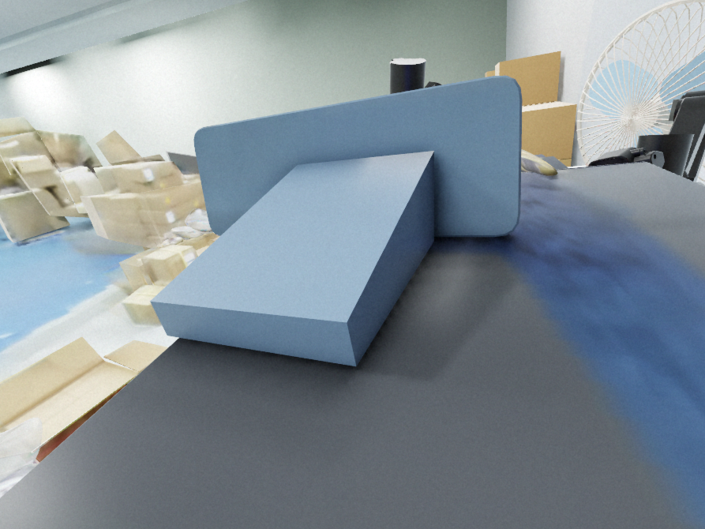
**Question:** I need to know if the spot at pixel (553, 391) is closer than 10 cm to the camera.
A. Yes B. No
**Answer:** A

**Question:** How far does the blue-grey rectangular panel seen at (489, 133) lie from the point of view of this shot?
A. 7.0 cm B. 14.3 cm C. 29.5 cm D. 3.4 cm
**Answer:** B

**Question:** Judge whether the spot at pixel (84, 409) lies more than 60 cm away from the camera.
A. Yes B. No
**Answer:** A

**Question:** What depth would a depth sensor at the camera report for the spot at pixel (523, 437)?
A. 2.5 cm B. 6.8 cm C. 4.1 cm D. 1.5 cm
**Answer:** B

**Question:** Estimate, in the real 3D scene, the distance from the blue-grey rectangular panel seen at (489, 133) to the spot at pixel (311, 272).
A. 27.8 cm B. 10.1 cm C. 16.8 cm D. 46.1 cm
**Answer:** B

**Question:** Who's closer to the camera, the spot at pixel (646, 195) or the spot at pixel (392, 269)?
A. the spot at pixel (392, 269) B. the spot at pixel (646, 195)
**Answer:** A

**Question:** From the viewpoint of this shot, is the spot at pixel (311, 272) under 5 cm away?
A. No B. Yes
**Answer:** A

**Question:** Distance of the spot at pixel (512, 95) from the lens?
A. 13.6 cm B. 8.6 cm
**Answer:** A

